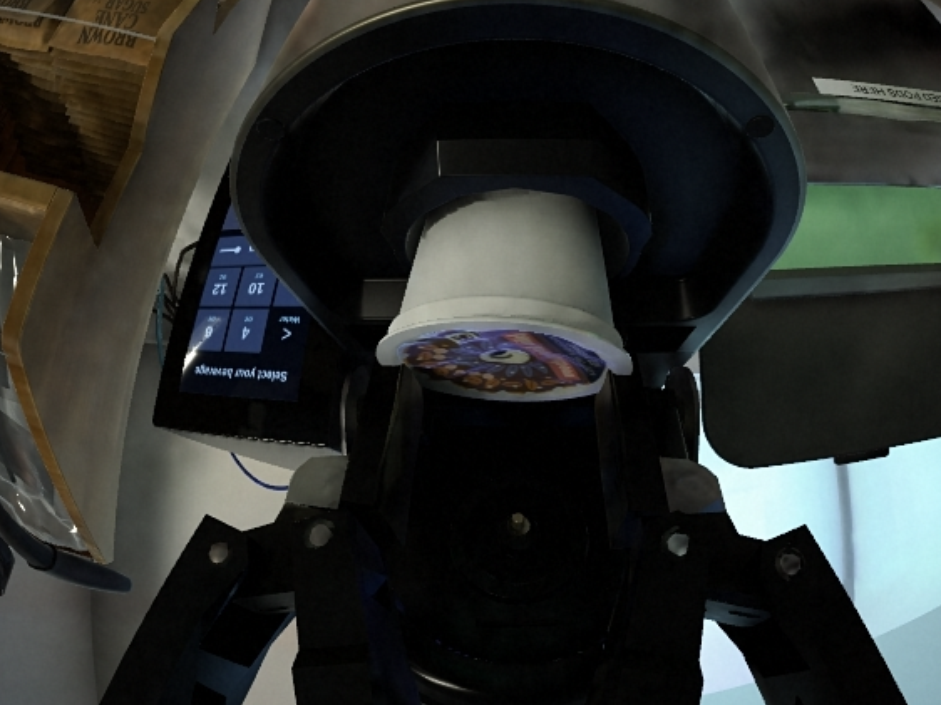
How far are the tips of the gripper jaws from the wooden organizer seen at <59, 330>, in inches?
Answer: About 6.1 inches straight-line.
